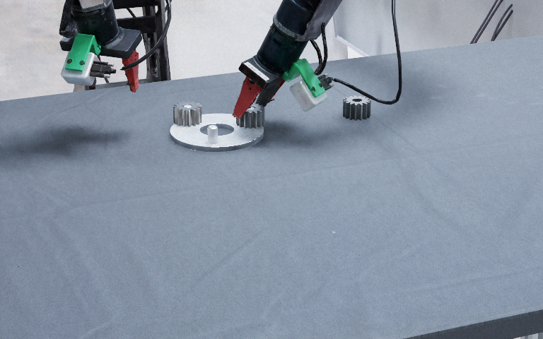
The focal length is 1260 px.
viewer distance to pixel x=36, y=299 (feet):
4.5
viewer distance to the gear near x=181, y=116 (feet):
6.1
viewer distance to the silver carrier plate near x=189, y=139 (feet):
5.9
